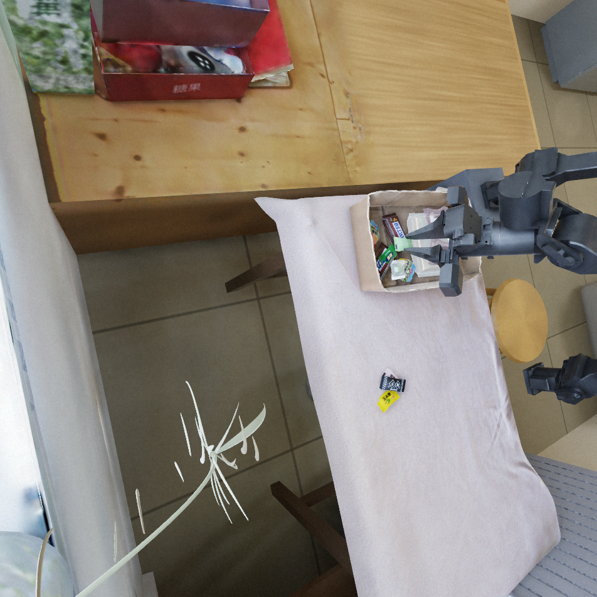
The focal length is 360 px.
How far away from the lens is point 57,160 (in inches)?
27.61

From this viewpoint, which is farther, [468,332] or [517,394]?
[517,394]

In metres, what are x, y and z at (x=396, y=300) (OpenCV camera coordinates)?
(0.193, 0.003, 0.704)

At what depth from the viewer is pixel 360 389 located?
641mm

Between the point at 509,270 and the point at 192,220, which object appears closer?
the point at 192,220

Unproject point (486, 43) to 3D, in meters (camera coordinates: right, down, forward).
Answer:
(0.712, -0.966, 1.363)

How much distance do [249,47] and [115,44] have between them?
308 millimetres

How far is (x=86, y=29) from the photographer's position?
593 mm

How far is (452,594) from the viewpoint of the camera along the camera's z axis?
68.4 cm

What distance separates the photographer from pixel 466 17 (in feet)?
4.351

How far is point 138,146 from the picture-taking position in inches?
30.31

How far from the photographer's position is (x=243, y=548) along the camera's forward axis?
121.6 centimetres

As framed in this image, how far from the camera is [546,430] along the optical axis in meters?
2.008

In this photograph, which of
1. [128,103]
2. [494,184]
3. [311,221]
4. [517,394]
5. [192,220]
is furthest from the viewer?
[517,394]

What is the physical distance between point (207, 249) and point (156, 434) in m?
0.636

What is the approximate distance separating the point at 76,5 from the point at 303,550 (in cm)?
160.5

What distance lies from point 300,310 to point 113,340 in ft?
2.393
